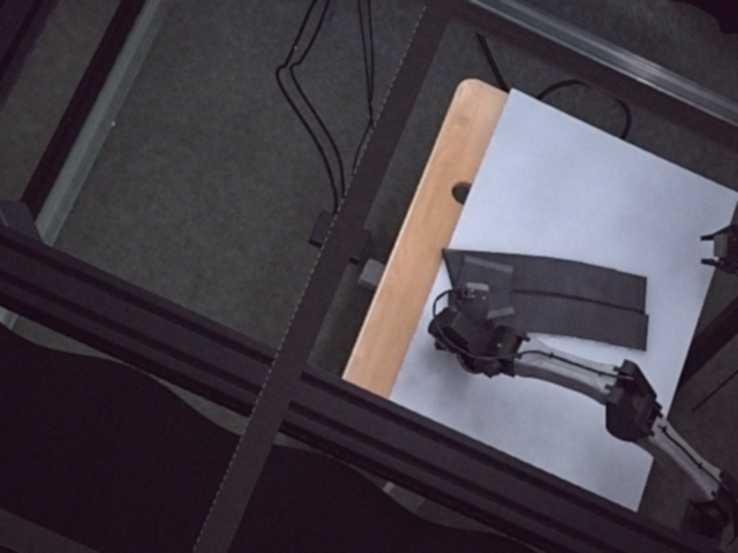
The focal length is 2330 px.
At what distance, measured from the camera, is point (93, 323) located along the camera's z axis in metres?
2.53

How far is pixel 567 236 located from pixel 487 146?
9.41 inches

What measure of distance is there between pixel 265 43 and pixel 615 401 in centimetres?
157.9

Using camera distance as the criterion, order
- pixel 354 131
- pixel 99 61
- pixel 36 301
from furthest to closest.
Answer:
1. pixel 354 131
2. pixel 99 61
3. pixel 36 301

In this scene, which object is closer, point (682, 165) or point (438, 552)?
point (438, 552)

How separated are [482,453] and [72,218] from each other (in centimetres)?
249.6

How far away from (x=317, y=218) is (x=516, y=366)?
43.61 inches

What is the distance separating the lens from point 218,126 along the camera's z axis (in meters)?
5.13

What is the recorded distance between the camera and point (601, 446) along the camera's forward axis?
433.4 centimetres

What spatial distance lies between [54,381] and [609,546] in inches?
25.34

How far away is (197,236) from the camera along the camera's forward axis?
5.00 meters

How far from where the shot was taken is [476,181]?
4498 millimetres

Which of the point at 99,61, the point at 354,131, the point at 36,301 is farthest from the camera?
the point at 354,131

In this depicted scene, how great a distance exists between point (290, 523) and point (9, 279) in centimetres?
46.1

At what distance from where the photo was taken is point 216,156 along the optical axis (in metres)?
5.10

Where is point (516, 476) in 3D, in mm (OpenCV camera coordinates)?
(164, 223, 2600)

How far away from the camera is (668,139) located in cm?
542.2

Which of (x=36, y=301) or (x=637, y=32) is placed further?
(x=637, y=32)

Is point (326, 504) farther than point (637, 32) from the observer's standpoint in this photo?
No

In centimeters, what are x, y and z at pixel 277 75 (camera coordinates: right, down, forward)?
(-20.5, -45.0, 521.0)

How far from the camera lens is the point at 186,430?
8.458 ft

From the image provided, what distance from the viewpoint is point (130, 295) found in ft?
8.41

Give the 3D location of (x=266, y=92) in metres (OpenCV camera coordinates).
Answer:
(-0.228, -0.410, 5.195)
